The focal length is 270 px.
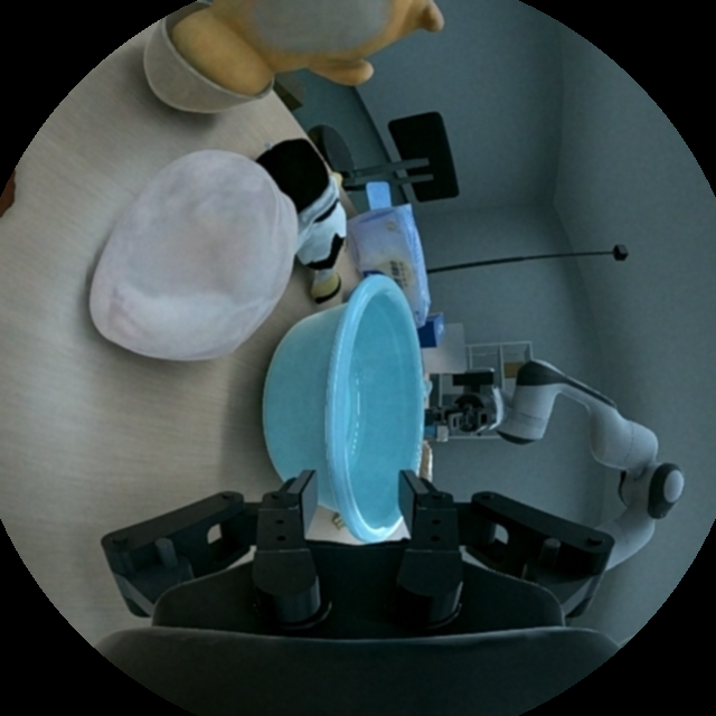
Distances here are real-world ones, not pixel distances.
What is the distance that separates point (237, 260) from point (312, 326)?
0.393ft

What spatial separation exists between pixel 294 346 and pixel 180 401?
0.091 m

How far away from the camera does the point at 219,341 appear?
0.344 ft

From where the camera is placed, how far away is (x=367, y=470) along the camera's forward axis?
1.013 ft

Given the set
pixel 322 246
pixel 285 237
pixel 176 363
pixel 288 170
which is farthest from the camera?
pixel 322 246

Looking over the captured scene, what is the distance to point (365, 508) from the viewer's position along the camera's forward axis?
238 mm

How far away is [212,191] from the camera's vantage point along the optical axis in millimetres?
69

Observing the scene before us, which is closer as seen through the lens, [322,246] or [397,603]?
[397,603]

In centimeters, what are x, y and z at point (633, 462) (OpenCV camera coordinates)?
(58.9, 22.4, 32.8)

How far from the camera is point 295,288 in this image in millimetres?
253

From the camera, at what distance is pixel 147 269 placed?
0.073 m

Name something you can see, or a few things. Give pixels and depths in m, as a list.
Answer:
- light blue bowl (351, 427): 0.343 m
- swivel chair (427, 154): 0.579 m
- thin dark pole (620, 252): 0.935 m

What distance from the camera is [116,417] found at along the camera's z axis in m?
0.097

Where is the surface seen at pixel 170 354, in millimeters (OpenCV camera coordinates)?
(-77, -2, 93)

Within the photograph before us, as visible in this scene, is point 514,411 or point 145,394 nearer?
point 145,394

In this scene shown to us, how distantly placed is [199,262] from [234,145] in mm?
179

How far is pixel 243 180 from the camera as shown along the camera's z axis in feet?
0.238

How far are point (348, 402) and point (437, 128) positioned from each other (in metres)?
0.689
